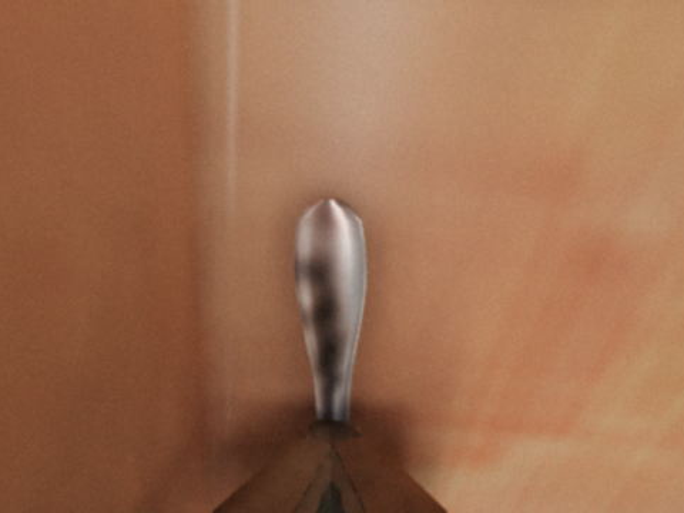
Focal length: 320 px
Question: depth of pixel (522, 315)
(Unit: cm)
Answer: 9.0

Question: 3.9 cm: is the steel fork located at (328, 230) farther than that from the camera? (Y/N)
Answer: Y.

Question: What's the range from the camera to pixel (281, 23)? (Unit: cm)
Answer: 6.3

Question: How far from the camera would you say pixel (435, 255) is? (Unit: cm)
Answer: 8.3

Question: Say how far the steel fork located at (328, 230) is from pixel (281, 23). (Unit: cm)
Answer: 4.2

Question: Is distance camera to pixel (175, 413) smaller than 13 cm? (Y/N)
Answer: Y.

